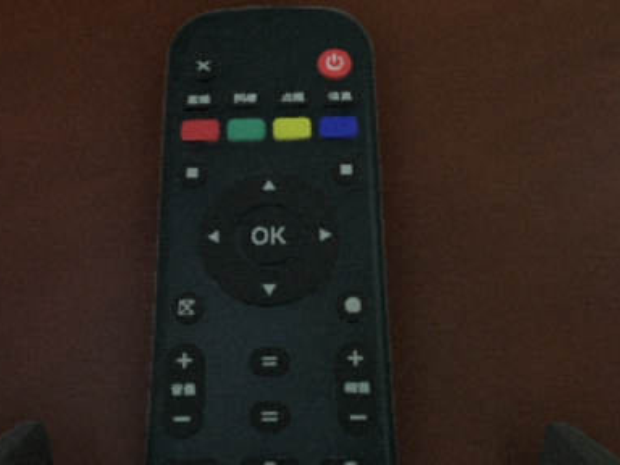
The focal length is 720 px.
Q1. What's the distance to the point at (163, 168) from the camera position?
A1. around 13.7cm

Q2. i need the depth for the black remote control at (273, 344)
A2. around 12.3cm

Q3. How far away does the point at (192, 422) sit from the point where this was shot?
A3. around 11.7cm

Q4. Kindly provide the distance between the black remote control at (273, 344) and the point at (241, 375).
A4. around 0.8cm

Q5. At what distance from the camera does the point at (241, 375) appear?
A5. around 12.1cm

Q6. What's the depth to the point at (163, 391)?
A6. around 11.9cm

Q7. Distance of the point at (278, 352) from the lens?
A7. around 12.2cm

